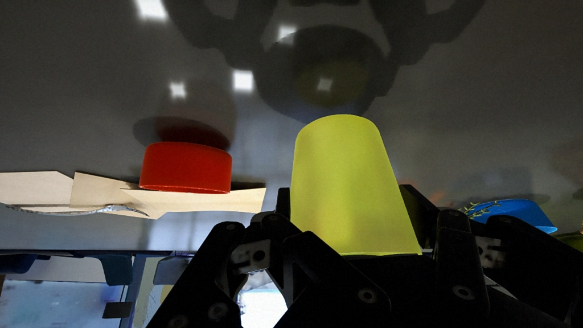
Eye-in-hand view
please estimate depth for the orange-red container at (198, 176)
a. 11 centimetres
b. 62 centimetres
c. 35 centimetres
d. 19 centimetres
d
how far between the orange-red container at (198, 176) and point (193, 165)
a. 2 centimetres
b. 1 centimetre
b
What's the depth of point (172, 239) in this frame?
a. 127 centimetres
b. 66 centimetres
b
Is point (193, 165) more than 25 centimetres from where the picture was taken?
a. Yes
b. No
b
